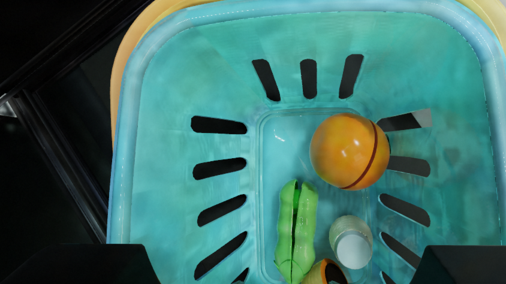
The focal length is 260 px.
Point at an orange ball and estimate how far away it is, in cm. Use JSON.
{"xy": [347, 151], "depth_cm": 17.7}
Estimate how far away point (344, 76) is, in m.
0.245
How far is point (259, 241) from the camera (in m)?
0.238
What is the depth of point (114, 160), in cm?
12.4
